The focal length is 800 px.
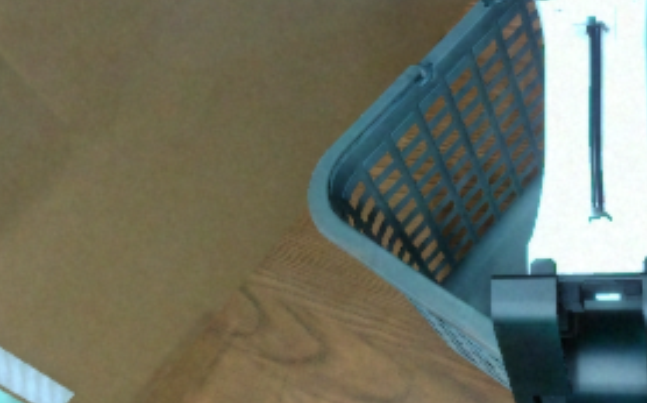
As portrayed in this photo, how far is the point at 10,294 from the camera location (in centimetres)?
75.6

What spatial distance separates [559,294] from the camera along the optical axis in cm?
39.4

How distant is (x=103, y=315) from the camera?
851mm

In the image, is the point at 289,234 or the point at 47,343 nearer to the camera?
the point at 47,343

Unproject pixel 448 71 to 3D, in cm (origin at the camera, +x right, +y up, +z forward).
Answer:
(10.9, 11.5, 72.6)

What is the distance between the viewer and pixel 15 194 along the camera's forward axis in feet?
2.369

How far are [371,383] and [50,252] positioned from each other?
0.362m

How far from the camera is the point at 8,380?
2.579 ft

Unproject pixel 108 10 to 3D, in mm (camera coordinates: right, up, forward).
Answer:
(-196, 173, 729)

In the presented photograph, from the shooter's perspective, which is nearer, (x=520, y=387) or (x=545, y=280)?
(x=545, y=280)

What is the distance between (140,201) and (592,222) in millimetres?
559

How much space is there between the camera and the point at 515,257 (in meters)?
0.856

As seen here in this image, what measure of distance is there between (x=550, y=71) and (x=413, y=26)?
688 millimetres

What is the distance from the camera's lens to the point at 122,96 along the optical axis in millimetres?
772

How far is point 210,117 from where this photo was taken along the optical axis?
34.04 inches

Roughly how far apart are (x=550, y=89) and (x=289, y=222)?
0.649 meters

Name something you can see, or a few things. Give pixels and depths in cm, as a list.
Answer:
- gray plastic basket (464, 322): 55.0 cm

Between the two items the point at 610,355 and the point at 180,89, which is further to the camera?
the point at 180,89
